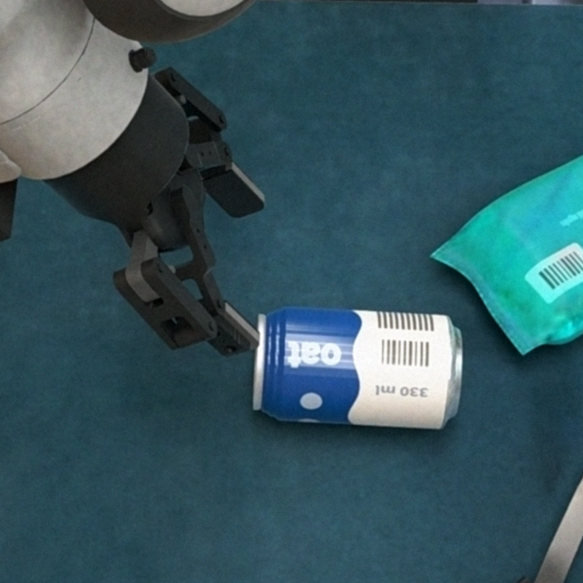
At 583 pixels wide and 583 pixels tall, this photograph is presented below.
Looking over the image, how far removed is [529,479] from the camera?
1.20 m

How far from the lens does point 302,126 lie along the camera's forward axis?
53.06 inches

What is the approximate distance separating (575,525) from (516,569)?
0.04m

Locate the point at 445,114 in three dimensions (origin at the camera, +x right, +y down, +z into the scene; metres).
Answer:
(0.100, -0.115, 1.361)

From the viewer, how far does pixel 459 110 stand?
136.4 cm

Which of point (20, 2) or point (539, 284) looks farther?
point (539, 284)

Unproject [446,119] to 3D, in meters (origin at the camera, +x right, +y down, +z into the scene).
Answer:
(0.100, -0.111, 1.358)

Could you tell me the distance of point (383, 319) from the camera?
1185 millimetres

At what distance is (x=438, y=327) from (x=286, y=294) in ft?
0.41

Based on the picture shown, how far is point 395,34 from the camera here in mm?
1400

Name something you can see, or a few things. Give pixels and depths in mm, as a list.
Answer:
- blue white drink can [423, 382]: 1170 mm

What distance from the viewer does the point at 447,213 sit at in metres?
1.31

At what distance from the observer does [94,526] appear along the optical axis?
1.17m

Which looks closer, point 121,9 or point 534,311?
point 121,9

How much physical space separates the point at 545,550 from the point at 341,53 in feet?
1.26

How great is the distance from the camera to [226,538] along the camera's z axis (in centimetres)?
116.7

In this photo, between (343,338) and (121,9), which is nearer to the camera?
(121,9)

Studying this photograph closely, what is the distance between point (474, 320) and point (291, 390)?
15.1cm
